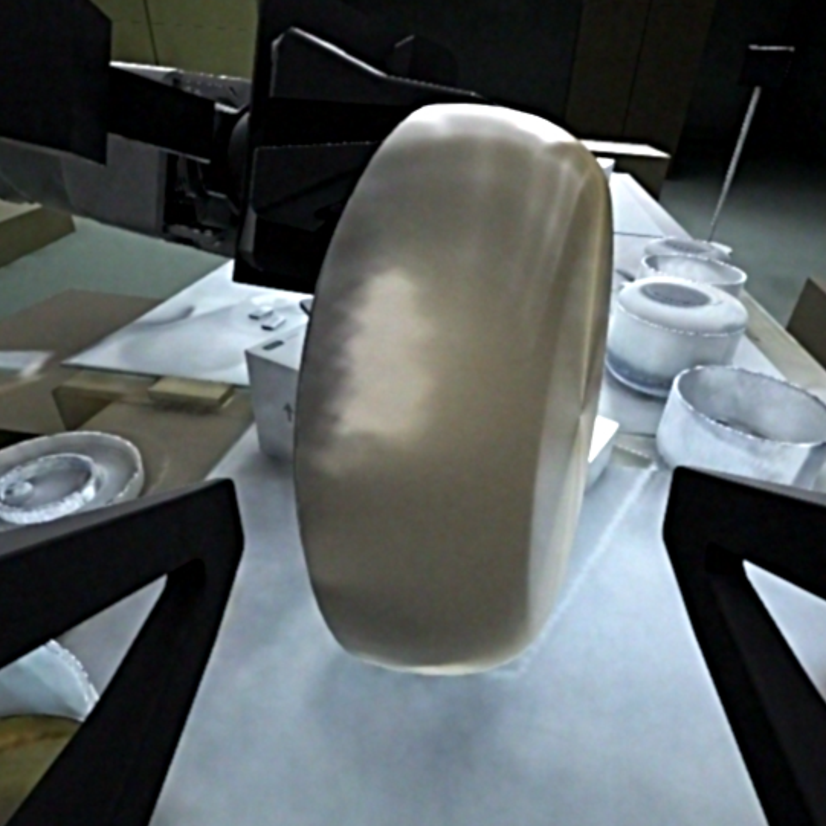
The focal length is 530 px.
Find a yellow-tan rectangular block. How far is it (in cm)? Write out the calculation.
Location: (199, 397)
Endpoints: (151, 386), (231, 396)
Apparent size = sqrt((231 - 151)^2 + (396 - 386)^2) = 81 px
True size: about 8.1 cm
Distance from the camera = focal length * true size / apparent size = 530 * 8.1 / 81 = 53.0 cm
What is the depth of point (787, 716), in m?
0.063
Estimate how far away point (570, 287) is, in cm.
9.2
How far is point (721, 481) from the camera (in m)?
0.072
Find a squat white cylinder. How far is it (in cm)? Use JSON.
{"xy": [718, 316], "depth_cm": 55.6}
